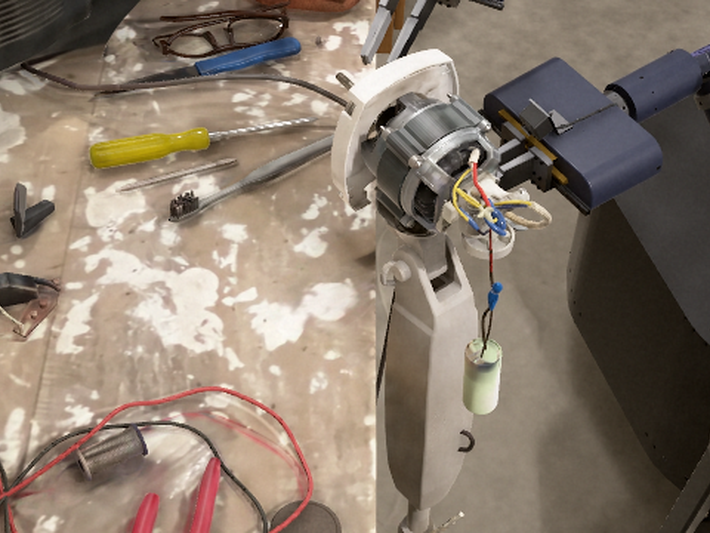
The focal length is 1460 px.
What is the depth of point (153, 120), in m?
1.421
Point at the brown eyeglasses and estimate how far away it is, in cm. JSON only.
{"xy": [249, 31], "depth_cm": 150.3}
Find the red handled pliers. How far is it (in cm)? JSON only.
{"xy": [206, 490], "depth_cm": 112.5}
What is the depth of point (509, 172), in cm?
132.7
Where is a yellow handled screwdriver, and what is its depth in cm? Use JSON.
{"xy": [119, 151], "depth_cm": 136.1}
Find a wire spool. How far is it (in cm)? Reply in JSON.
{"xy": [108, 453], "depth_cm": 113.7}
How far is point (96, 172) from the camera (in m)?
1.372
